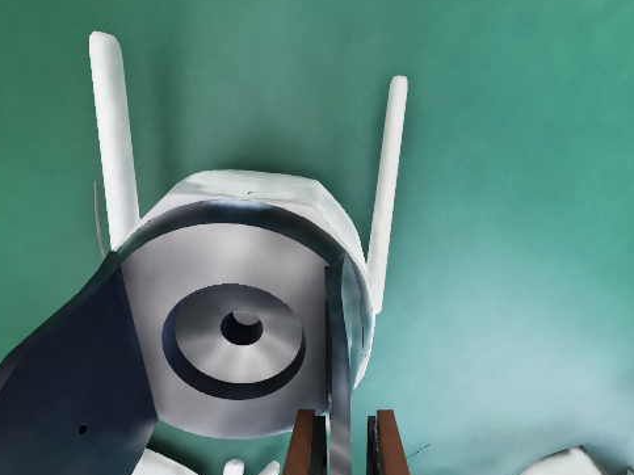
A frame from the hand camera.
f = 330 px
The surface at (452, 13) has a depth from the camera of 0.17 m.
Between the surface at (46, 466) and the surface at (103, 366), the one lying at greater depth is the surface at (103, 366).
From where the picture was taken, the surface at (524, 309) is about 0.22 m away.
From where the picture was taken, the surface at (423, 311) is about 0.23 m away.
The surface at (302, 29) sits 0.17 m from the camera.
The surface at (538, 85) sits 0.17 m from the camera.
